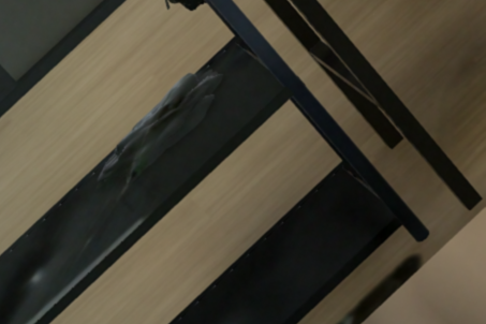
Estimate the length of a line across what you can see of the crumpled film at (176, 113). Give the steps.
Real span ≈ 29.2 cm
Endpoints: (106, 186), (217, 72)
Span in the image = √((217 − 106)² + (186 − 72)²) = 159 px
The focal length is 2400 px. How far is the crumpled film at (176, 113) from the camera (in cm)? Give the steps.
Depth = focal length × real span ÷ span in the image = 2400 × 29.2 ÷ 159 = 440.8 cm
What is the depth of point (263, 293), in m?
4.470
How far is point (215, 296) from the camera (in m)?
4.567
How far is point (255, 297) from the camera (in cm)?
447.6
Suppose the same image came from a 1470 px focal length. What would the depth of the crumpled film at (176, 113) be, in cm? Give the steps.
Depth = focal length × real span ÷ span in the image = 1470 × 29.2 ÷ 159 = 270.0 cm
